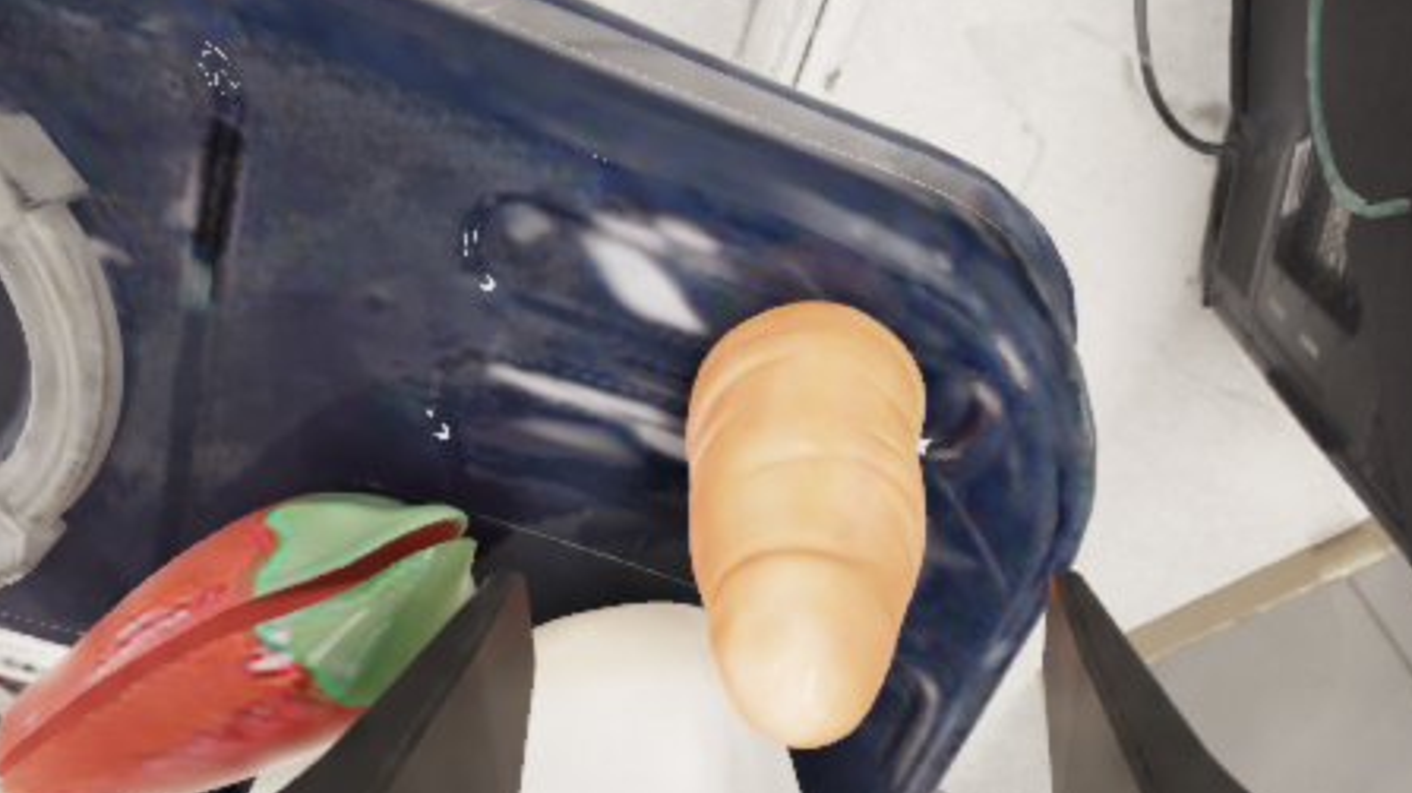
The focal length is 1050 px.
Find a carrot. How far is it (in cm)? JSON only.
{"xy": [807, 560], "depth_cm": 9.6}
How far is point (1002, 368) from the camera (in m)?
0.137
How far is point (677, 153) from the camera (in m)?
0.125
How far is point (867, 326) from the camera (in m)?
0.129
